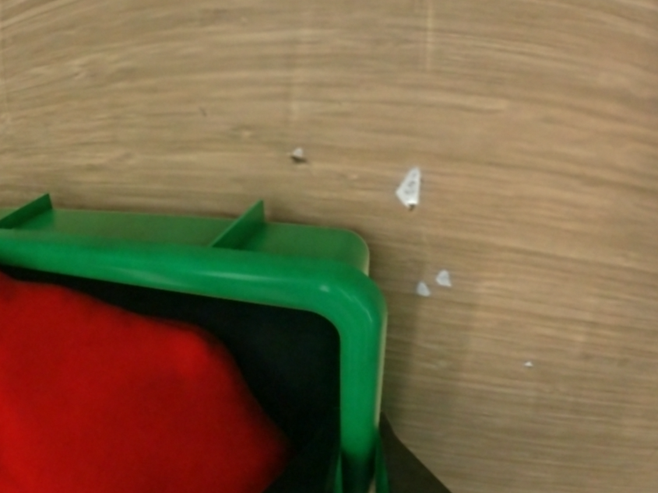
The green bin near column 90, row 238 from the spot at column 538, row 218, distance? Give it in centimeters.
roughly 16.7 centimeters
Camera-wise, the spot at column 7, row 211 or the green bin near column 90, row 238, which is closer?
The green bin near column 90, row 238, it seems.
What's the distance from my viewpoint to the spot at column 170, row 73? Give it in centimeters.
About 18.2 centimeters.
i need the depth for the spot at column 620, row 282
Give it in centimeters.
Approximately 16.1 centimeters.
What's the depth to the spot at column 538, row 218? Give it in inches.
Somewhere near 6.4 inches.
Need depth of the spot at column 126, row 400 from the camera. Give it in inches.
Its depth is about 4.7 inches.
